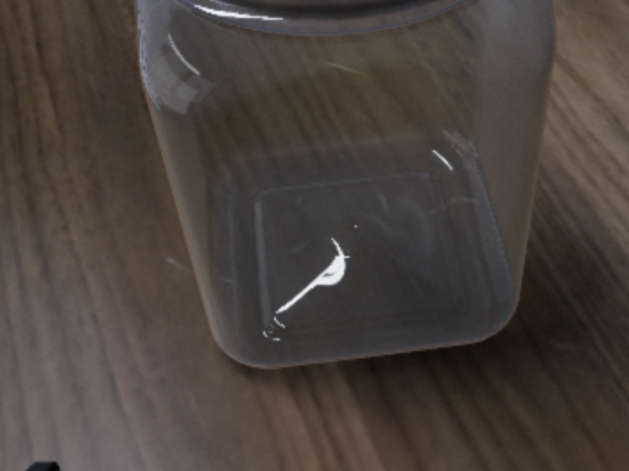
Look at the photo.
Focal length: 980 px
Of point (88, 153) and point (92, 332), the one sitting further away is point (88, 153).
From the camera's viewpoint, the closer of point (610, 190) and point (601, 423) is point (601, 423).
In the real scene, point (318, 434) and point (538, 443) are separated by 5.6 cm, point to point.
